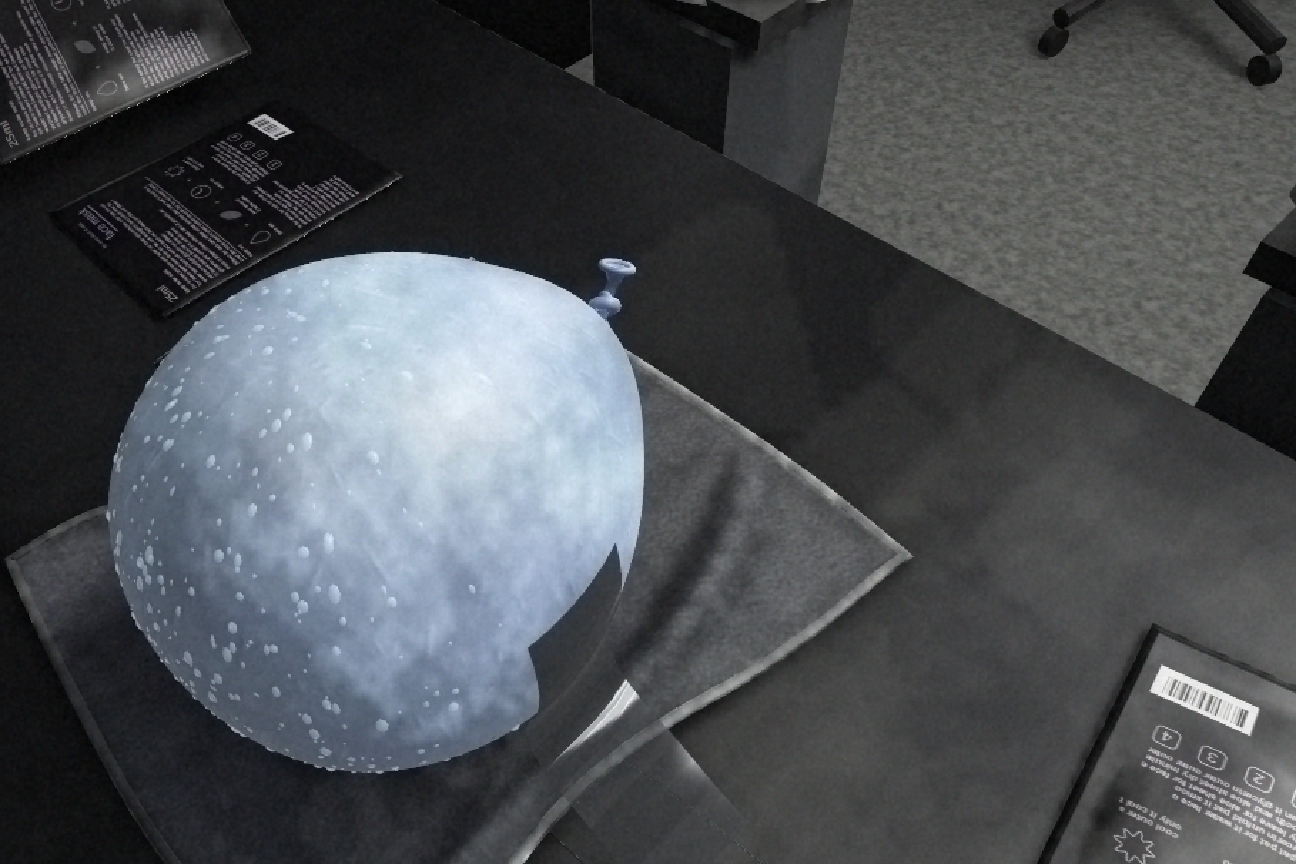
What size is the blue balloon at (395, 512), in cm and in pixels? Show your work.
True span ≈ 17.2 cm
Edges: (108, 503), (639, 520)
Apparent span = √((639 - 108)² + (520 - 503)²) = 531 px
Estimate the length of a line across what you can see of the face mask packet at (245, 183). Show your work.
True span ≈ 17.3 cm
Edges: (105, 265), (334, 132)
Apparent span = √((334 - 105)² + (265 - 132)²) = 265 px
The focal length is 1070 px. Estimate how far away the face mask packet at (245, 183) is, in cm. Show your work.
Depth = focal length × true span / apparent span = 1070 × 17.3 / 265 = 69.9 cm
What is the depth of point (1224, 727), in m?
0.41
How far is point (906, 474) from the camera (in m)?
0.50
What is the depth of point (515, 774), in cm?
41.5
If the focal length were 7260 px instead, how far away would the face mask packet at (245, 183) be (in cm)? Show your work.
Depth = focal length × true span / apparent span = 7260 × 17.3 / 265 = 474.0 cm
